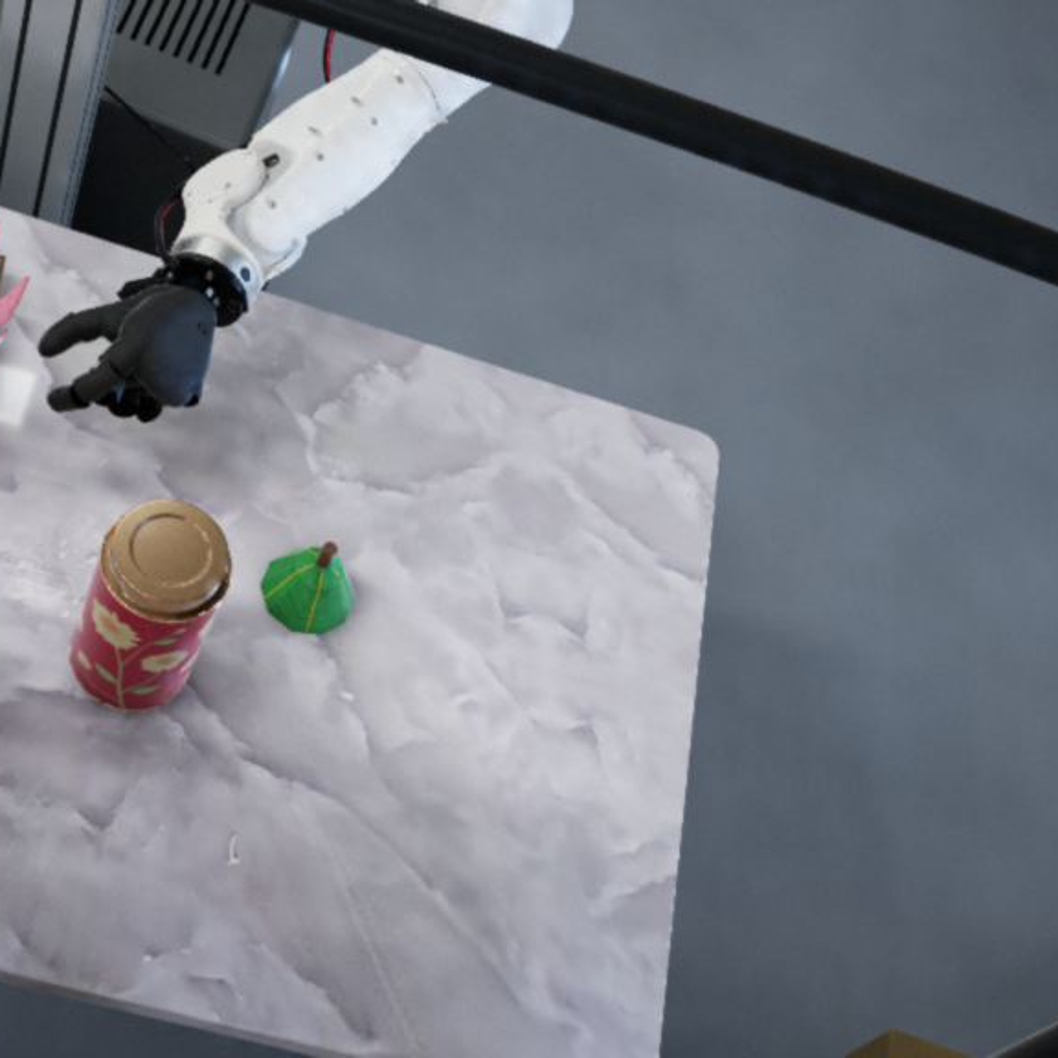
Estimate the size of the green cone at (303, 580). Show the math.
Actual size ≈ 7.9 cm
Edge pixels: (295, 549), (319, 635)
Size in the image = √((319 − 295)² + (635 − 549)²) = 89 px
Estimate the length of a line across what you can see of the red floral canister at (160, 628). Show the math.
Actual size ≈ 10.1 cm
Edge pixels: (82, 603), (203, 642)
Size in the image = √((203 − 82)² + (642 − 603)²) = 127 px
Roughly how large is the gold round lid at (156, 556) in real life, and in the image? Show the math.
Actual size ≈ 9.2 cm
Edge pixels: (108, 556), (229, 556)
Size in the image = 229 − 108 = 121 px
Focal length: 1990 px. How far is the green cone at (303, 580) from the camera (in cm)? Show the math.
Distance = focal length × actual size / size in the image = 1990 × 7.9 / 89 = 176.6 cm
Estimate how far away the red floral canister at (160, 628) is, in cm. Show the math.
Distance = focal length × actual size / size in the image = 1990 × 10.1 / 127 = 158.3 cm
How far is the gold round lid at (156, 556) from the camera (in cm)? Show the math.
Distance = focal length × actual size / size in the image = 1990 × 9.2 / 121 = 151.3 cm
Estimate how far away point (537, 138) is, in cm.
315.0
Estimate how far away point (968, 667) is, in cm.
292.5
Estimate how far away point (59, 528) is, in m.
1.715
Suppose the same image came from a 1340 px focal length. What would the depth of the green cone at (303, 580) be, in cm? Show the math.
Distance = focal length × actual size / size in the image = 1340 × 7.9 / 89 = 118.9 cm
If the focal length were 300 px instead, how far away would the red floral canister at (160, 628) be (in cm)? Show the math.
Distance = focal length × actual size / size in the image = 300 × 10.1 / 127 = 23.9 cm
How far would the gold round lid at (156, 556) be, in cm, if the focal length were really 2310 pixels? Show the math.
Distance = focal length × actual size / size in the image = 2310 × 9.2 / 121 = 175.6 cm
